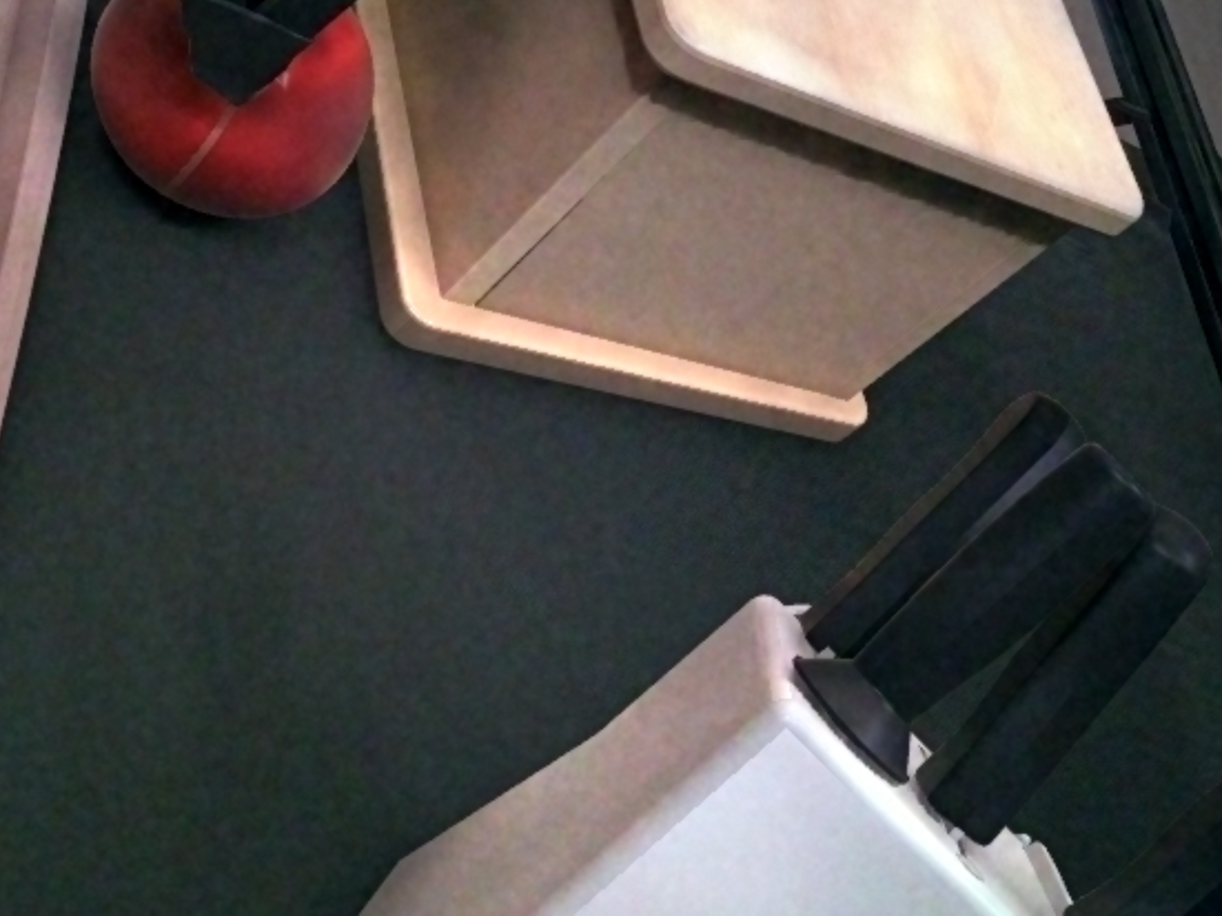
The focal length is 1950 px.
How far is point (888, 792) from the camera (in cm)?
26.8
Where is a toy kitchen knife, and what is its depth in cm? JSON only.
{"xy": [1138, 615], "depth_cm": 27.6}
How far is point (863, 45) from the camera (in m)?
0.43
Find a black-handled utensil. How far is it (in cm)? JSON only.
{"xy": [1054, 553], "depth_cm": 26.8}
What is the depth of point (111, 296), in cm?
41.5
